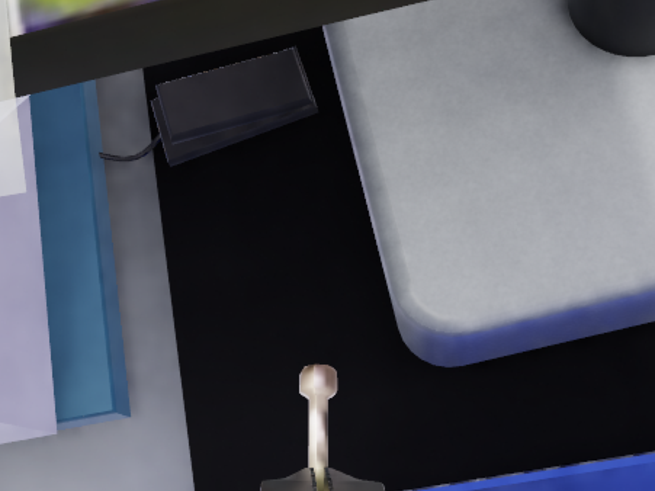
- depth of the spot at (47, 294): 106.0 cm
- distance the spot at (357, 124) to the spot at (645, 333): 44.1 cm
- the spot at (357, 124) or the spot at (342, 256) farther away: the spot at (342, 256)
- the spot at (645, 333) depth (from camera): 100.7 cm
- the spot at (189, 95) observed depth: 112.1 cm
